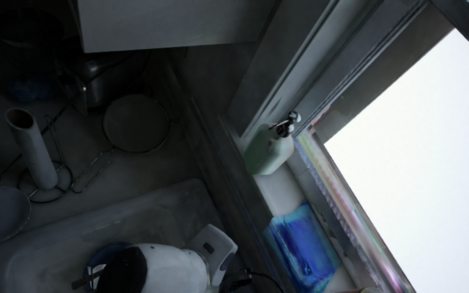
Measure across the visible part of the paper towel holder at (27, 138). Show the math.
True size ~ 5.3 cm
Edge pixels: (20, 152), (43, 142)
Size in pixels = sqrt((43 - 20)**2 + (152 - 142)**2) = 25 px
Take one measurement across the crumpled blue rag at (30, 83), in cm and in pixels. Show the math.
True size ~ 7.7 cm
Edge pixels: (29, 72), (33, 98)
Size in pixels = sqrt((33 - 29)**2 + (98 - 72)**2) = 26 px
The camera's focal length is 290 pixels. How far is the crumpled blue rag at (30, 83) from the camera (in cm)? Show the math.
Depth = focal length * true size / size in pixels = 290 * 7.7 / 26 = 85.9 cm
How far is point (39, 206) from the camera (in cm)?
73.1
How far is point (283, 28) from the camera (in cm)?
49.9
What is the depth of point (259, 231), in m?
0.779
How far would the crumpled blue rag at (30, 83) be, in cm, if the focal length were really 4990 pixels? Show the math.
Depth = focal length * true size / size in pixels = 4990 * 7.7 / 26 = 1477.8 cm
